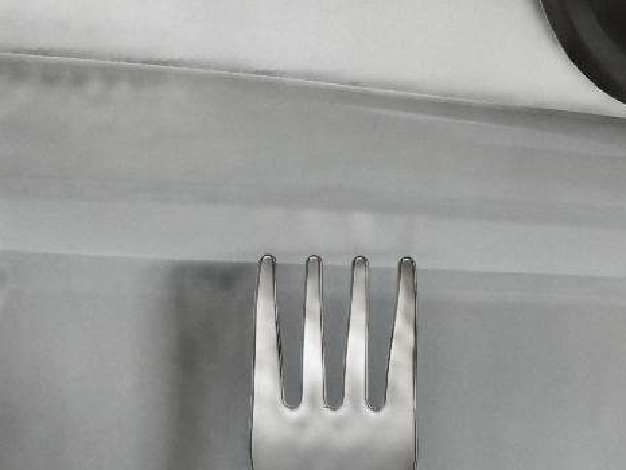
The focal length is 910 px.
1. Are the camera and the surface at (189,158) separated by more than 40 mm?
yes
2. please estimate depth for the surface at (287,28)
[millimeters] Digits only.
97
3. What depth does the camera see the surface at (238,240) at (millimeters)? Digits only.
125
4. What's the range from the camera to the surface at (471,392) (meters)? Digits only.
0.175
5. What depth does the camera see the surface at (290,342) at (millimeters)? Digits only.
163
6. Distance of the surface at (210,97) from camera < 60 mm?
no
